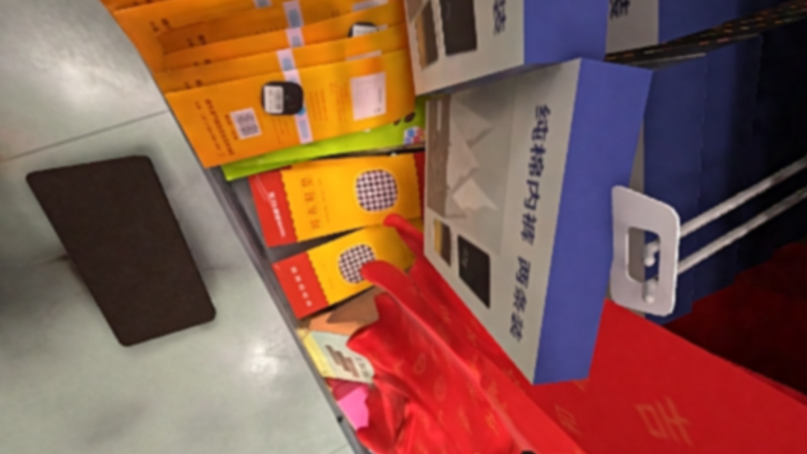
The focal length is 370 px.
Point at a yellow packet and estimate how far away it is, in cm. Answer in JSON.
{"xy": [353, 205], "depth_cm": 58.0}
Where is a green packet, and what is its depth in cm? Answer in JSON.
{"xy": [414, 130], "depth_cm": 57.1}
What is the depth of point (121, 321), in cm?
62.9
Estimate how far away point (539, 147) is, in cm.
15.1
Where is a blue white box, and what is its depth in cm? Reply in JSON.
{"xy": [498, 202], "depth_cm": 19.0}
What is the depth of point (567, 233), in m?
0.147
